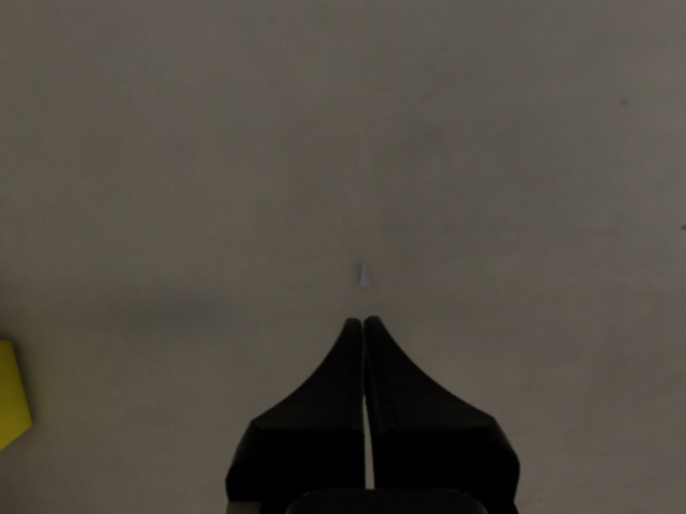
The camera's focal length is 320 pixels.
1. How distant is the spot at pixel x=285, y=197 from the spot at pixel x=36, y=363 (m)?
The distance is about 0.184 meters.
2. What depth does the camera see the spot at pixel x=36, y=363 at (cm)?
19.3 centimeters from the camera.
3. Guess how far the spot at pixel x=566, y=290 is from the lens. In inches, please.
Close to 6.5 inches.
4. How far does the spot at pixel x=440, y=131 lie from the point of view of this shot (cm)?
Its depth is about 14.9 centimeters.
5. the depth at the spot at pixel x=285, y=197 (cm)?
Roughly 16.0 centimeters from the viewpoint.
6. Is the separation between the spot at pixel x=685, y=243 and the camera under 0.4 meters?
yes
